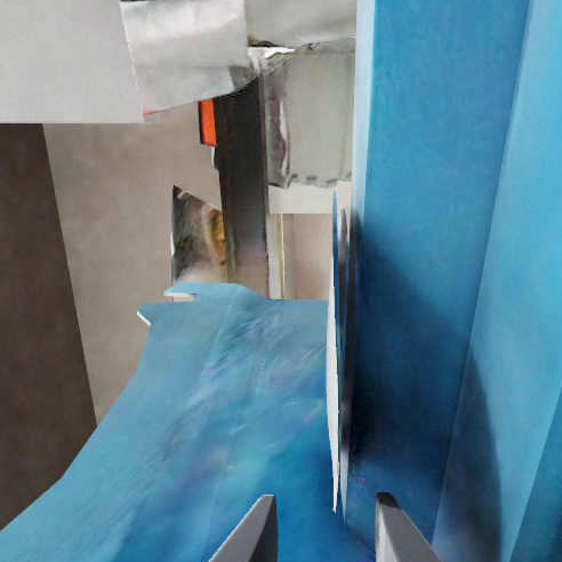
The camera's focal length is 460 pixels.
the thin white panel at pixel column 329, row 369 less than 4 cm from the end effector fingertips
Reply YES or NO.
NO
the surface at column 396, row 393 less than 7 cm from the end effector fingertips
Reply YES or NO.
YES
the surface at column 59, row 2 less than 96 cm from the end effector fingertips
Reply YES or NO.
YES
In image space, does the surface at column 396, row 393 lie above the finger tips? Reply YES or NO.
YES
